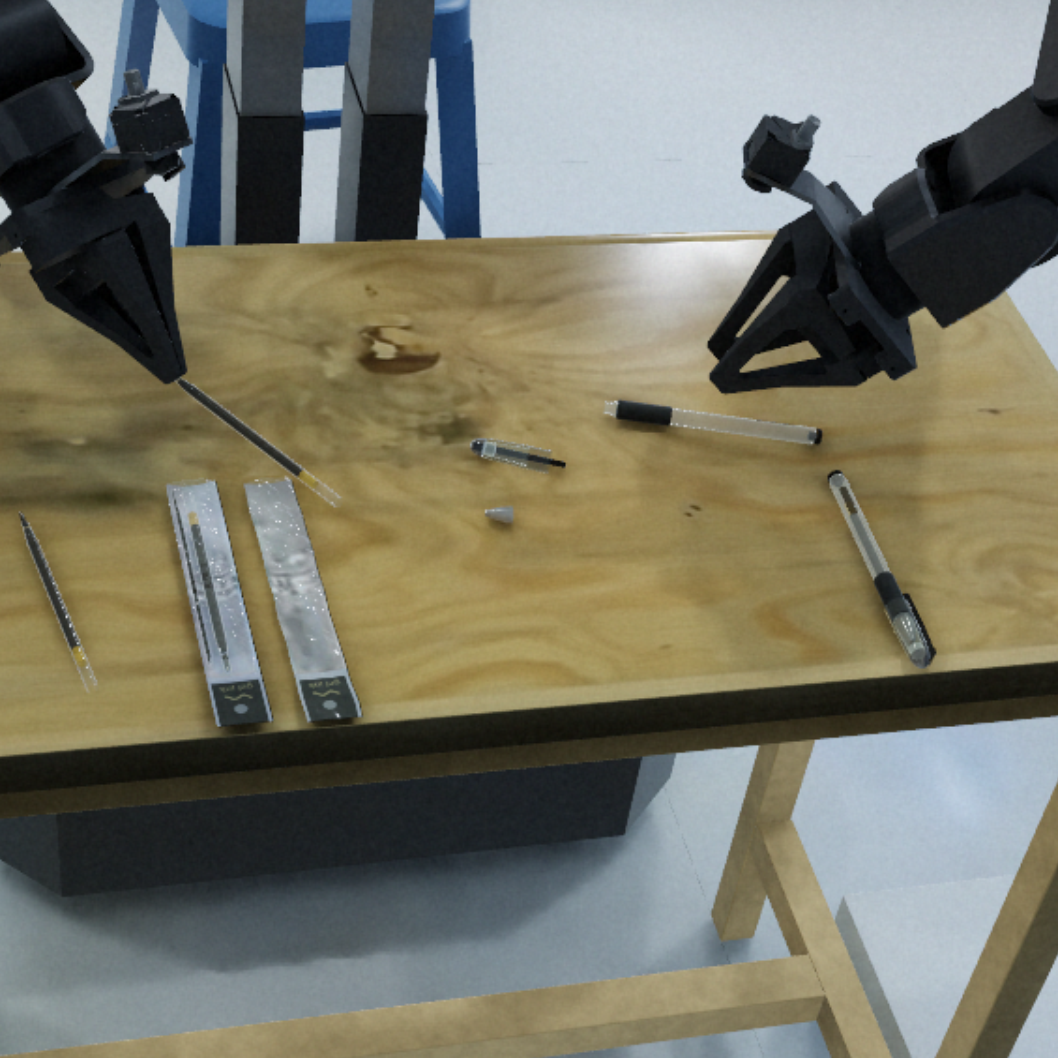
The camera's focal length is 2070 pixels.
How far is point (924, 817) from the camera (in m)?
1.925
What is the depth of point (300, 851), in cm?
172.7
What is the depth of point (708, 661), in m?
1.017
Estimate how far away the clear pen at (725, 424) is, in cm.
114.4
